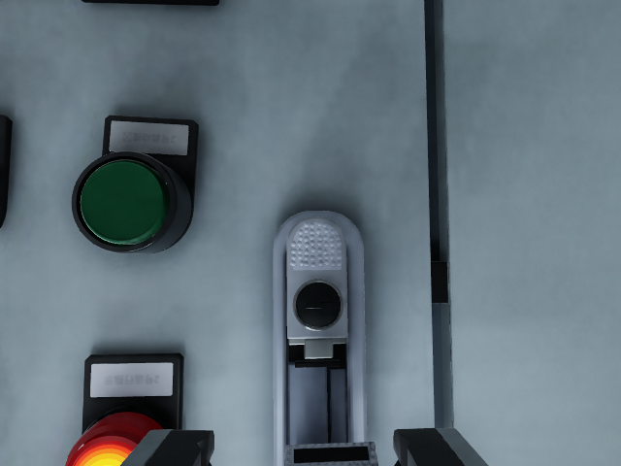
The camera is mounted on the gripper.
Operator: The surface at (x=310, y=66) and the surface at (x=80, y=418): distance?
(a) 145 millimetres
(b) 89 millimetres
(c) 235 millimetres
Robot: (a) 145 millimetres
Operator: What distance is the surface at (x=310, y=66) from the camera at?
(a) 168 millimetres
(b) 242 millimetres
(c) 116 millimetres
(d) 80 millimetres
Robot: (c) 116 millimetres
Operator: I'm wondering how far the surface at (x=245, y=388) is from the surface at (x=532, y=445).
(a) 102 millimetres
(b) 145 millimetres
Robot: (a) 102 millimetres
